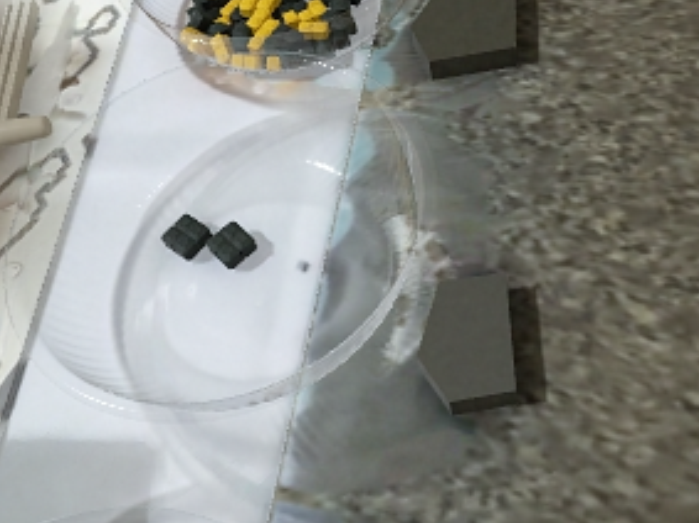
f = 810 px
Which of point (90, 3) or point (203, 240) is the shorter distance from the camera?
point (203, 240)
I'd like the distance from the camera to the clear bowl near (124, 321).
349 mm
Looking at this photo, what's the depth of point (50, 423)?
335 mm
Judging by depth only, is point (512, 437) nearer to the viewer than point (492, 99)? True or false?
true
